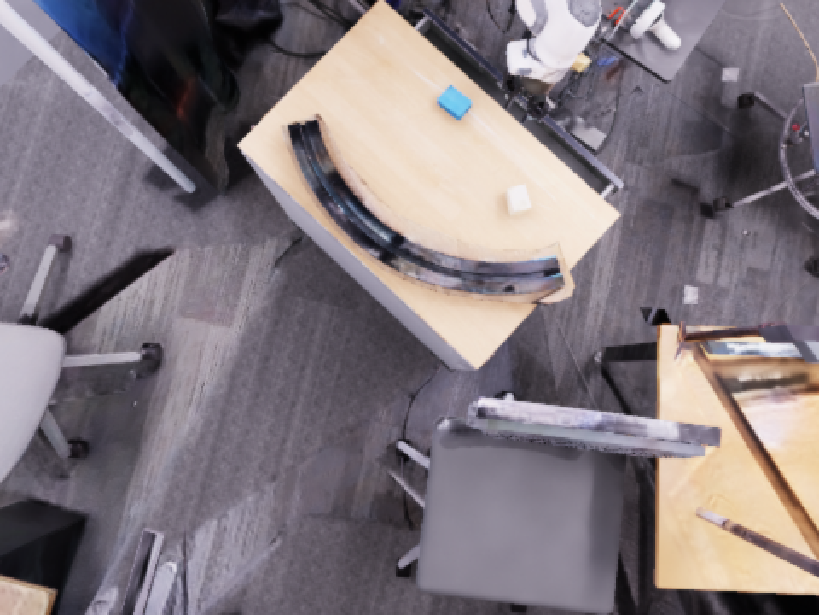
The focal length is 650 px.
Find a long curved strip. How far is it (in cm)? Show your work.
Pixel: (502, 275)
Endpoints: (292, 160), (556, 302)
Size in pixels = √((556 - 292)² + (302 - 160)²) = 300 px
Real size ≈ 61.4 cm
Depth = focal length × real size / size in pixels = 650 × 61.4 / 300 = 133.0 cm
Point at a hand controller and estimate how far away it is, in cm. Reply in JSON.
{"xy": [666, 33], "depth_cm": 154.8}
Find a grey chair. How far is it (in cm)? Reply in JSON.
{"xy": [517, 506], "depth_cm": 173.5}
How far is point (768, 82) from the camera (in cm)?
234.4
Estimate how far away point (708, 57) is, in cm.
235.1
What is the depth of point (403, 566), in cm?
210.2
